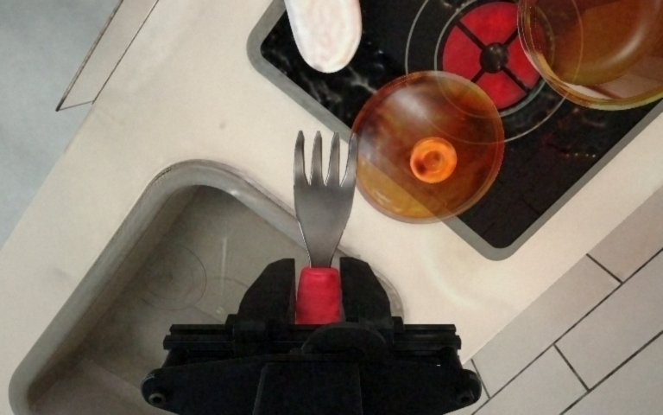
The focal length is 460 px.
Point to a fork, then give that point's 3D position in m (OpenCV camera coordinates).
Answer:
(329, 225), at (-0.001, 0.007, 0.186)

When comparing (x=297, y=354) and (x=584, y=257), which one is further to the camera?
(x=584, y=257)

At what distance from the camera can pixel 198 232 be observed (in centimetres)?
33.6

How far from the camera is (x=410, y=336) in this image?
15.5cm

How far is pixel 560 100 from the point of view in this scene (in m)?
0.243

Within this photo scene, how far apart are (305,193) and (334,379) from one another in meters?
0.078

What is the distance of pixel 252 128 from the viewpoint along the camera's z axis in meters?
0.250

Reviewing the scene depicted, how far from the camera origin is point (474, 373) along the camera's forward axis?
0.453 ft

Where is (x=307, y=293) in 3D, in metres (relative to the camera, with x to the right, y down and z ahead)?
(-0.010, 0.035, 0.187)

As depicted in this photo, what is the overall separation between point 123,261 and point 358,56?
0.181 metres

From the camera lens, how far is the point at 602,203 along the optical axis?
268mm

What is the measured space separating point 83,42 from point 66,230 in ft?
2.328

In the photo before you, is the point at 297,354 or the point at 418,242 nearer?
the point at 297,354

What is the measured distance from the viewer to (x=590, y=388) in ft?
0.729

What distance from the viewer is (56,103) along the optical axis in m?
0.870

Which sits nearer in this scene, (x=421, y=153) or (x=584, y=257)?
(x=421, y=153)

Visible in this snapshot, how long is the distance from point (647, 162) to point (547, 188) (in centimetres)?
5.8

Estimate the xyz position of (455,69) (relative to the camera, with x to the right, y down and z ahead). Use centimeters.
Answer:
(6.4, -7.1, 23.7)

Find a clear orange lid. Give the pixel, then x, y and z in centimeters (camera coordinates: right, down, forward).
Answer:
(449, 159), at (5.9, -2.4, 23.0)
